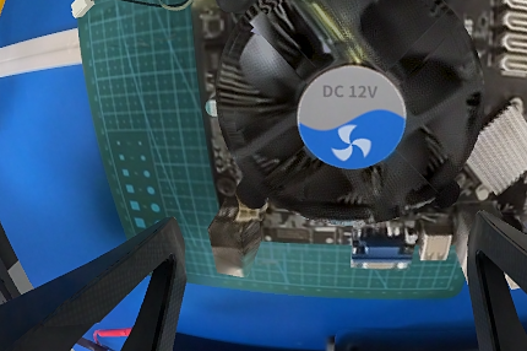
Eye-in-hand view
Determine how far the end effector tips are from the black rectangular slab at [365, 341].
14.0 centimeters
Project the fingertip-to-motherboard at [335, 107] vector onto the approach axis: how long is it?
1.3 centimeters
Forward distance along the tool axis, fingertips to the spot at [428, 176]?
2.6 centimeters
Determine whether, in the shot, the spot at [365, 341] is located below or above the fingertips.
below
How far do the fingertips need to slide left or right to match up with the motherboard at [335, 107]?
0.2 centimeters right
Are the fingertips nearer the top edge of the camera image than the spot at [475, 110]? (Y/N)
N
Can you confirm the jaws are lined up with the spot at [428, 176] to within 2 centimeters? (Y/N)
N
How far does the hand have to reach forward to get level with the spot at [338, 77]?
1.4 centimeters
